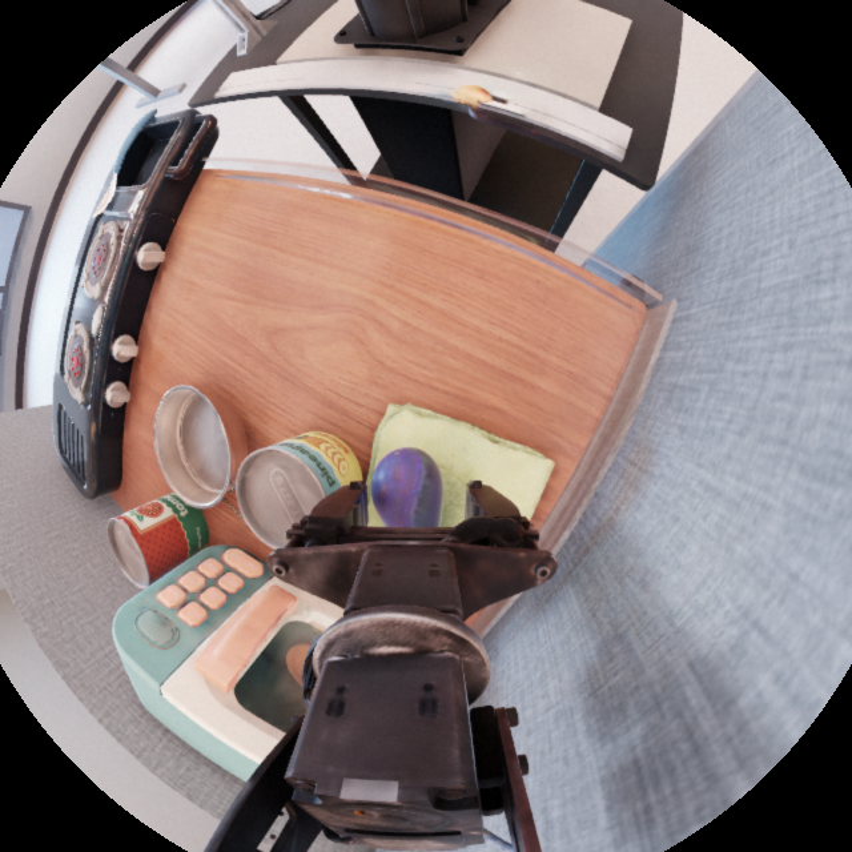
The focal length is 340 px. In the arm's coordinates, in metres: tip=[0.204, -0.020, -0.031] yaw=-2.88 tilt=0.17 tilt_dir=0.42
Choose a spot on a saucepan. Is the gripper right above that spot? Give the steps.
Saucepan: pixel (207, 427)
Spot straight below the gripper: (427, 482)
Offset right in the picture: about -0.188 m
Offset up in the picture: about 0.028 m
Picture right, in the arm's axes = (cos(yaw), sin(yaw)) = (cos(-2.88), sin(-2.88)) = (-0.966, -0.259)
Picture up, in the arm's axes = (-sin(yaw), cos(yaw)) = (0.259, -0.966)
Move = offset right * picture right + offset up * picture up = -0.188 * (-0.966, -0.259) + 0.028 * (0.259, -0.966) = (0.189, 0.022) m
New position = tip + move = (0.204, -0.020) + (0.189, 0.022) = (0.393, 0.002) m
Distance to move = sqrt(0.189^2 + 0.022^2) = 0.190 m
Lined up (within 0.02 m)? 0.190 >= 0.02, so no
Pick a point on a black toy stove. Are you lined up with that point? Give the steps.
Black toy stove: pixel (109, 241)
Spot straight below the gripper: (427, 482)
Offset right in the picture: about -0.309 m
Offset up in the picture: about 0.215 m
Picture right, in the arm's axes = (cos(yaw), sin(yaw)) = (cos(-2.88), sin(-2.88)) = (-0.966, -0.259)
Picture up, in the arm's axes = (-sin(yaw), cos(yaw)) = (0.259, -0.966)
Move = offset right * picture right + offset up * picture up = -0.309 * (-0.966, -0.259) + 0.215 * (0.259, -0.966) = (0.354, -0.128) m
New position = tip + move = (0.204, -0.020) + (0.354, -0.128) = (0.558, -0.148) m
Distance to move = sqrt(0.354^2 + (-0.128)^2) = 0.376 m
Lined up (within 0.02 m)? 0.376 >= 0.02, so no
